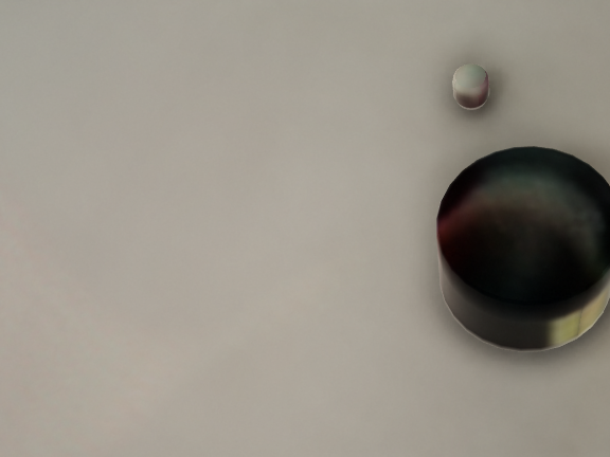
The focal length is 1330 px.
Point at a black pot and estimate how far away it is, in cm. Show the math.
Position in the image: (546, 206)
Edge pixels: (530, 145), (530, 352)
Span in the image = 352 - 145 = 207 px
Real span ~ 5.8 cm
Distance = focal length * real span / span in the image = 1330 * 5.8 / 207 = 37.3 cm
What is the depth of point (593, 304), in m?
0.361
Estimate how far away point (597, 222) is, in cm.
35.5
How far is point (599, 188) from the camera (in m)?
0.359
